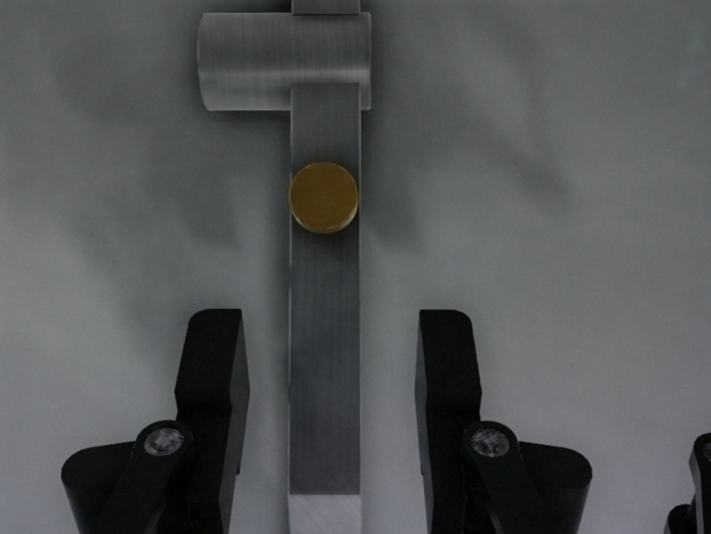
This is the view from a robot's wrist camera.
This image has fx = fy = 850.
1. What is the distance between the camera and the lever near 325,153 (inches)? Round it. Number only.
6
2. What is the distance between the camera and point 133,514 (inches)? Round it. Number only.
4
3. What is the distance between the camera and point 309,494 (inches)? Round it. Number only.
5
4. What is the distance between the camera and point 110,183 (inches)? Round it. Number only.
6
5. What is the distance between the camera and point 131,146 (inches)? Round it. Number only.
7
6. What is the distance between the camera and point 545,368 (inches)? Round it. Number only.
6
